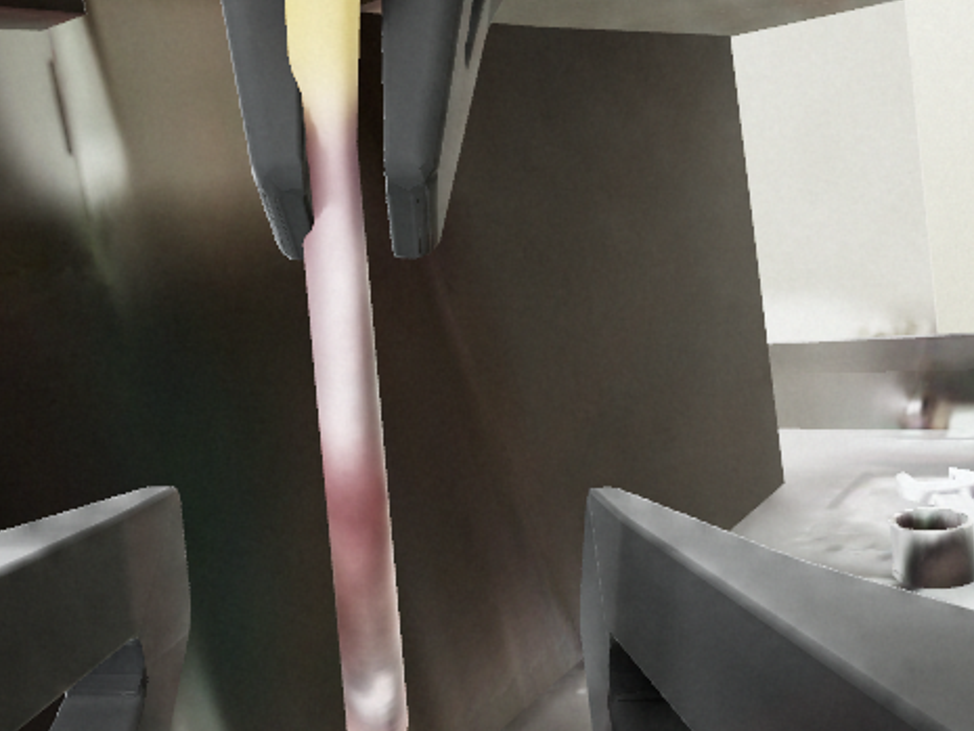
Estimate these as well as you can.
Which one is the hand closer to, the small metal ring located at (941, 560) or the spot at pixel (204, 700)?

the spot at pixel (204, 700)

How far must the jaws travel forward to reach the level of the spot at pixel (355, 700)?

~0.9 centimetres

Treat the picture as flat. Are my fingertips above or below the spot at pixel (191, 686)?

above

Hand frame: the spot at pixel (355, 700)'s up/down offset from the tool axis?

down 2.4 centimetres

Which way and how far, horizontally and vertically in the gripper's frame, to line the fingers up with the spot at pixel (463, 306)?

right 1.3 centimetres, then down 4.5 centimetres

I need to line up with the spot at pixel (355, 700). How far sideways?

left 0.4 centimetres

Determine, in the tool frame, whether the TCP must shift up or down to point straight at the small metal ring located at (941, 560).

down

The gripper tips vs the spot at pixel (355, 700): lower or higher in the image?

higher

